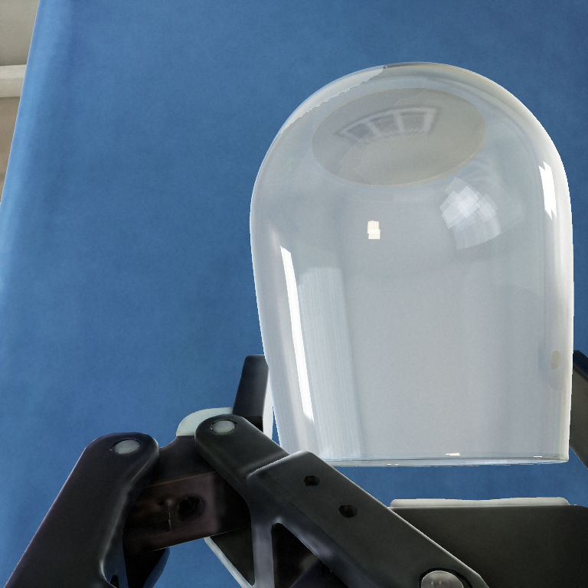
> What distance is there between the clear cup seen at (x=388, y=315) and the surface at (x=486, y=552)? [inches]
Around 2.0 in
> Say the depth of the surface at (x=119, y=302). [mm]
Around 236 mm
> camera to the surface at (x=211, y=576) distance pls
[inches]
Around 8.2 in
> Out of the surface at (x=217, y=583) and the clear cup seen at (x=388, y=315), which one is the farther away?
The surface at (x=217, y=583)
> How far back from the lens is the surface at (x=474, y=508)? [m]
Around 0.093 m
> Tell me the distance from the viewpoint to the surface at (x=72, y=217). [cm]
Around 24.7 cm
